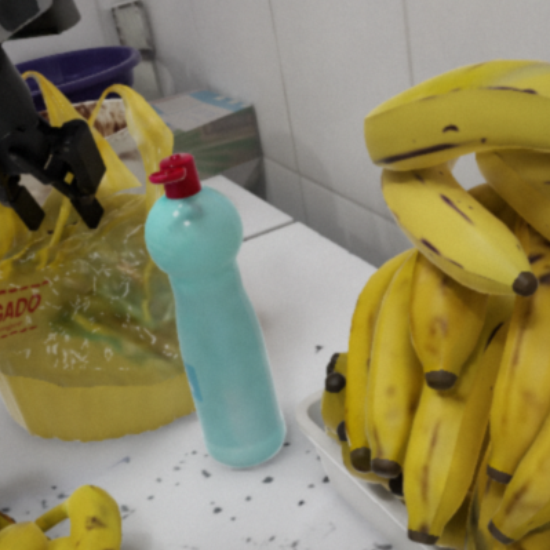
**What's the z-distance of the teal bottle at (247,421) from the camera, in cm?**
60.5 cm.

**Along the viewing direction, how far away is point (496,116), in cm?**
33.8 cm.

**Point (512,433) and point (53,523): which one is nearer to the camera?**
Point (512,433).

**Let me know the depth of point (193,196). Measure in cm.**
54.9 cm.

